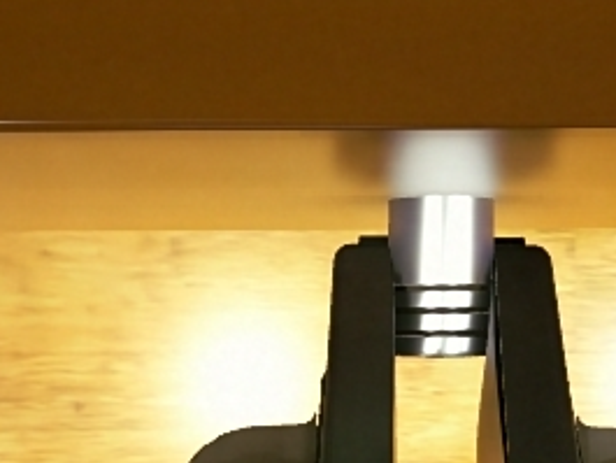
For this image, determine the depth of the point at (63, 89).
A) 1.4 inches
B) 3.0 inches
B
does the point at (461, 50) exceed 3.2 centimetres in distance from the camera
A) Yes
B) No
A
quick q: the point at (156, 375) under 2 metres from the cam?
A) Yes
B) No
A
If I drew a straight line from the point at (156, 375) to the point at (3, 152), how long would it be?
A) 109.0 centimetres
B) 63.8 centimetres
A
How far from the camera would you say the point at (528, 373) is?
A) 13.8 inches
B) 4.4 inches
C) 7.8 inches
B
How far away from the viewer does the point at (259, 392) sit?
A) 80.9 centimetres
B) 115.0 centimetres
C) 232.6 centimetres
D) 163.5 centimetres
B
